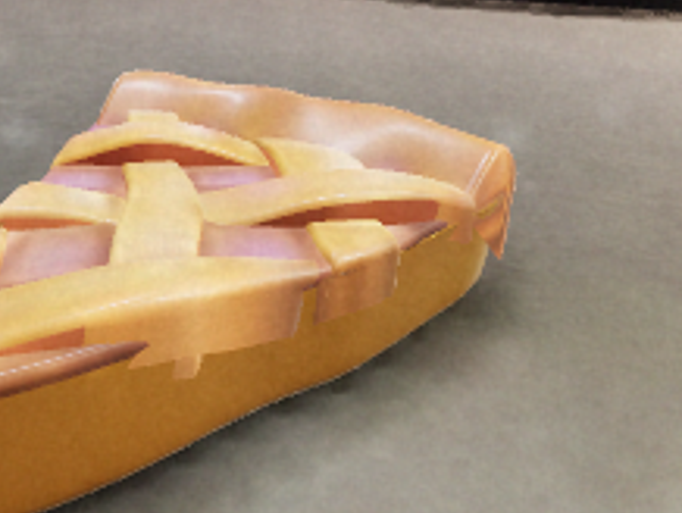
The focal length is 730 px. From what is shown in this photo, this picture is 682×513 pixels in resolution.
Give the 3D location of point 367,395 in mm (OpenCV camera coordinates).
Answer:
(2, 13, 76)

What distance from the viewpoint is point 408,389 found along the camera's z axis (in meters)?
0.077

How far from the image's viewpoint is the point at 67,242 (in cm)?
6.5

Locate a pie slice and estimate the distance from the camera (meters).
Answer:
[283, 276], 0.063 meters

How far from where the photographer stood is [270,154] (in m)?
0.086

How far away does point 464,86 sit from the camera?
0.622ft

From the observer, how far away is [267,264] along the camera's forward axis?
6.3 cm

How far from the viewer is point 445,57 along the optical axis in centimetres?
21.9

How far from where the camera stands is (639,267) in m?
0.107

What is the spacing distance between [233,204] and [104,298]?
23 mm

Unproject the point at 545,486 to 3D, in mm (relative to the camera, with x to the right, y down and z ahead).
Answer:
(17, 19, 68)

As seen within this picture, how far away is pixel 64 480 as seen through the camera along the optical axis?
0.056m
